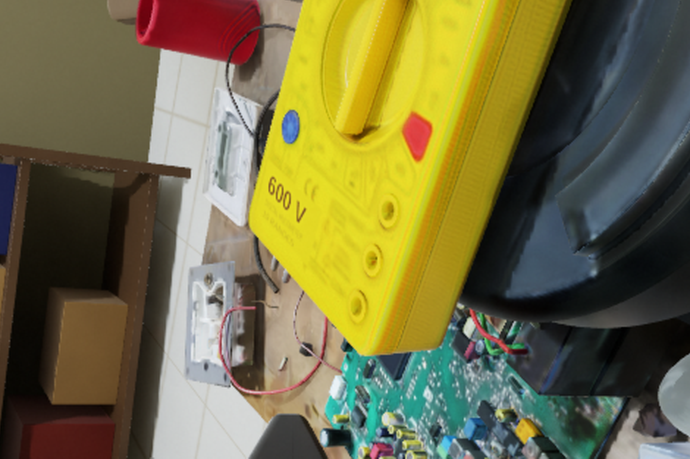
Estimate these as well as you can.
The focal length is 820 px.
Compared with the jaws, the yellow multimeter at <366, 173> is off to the right.
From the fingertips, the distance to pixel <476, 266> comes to 9.7 cm.
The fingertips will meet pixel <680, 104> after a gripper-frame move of 6.9 cm to the right, 3.4 cm up and 5.1 cm forward.
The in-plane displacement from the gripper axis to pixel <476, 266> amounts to 4.5 cm to the right and 1.7 cm down.
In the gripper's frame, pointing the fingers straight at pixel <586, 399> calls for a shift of 10.9 cm to the right and 11.2 cm down.
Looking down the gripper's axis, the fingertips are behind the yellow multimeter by 9.3 cm.
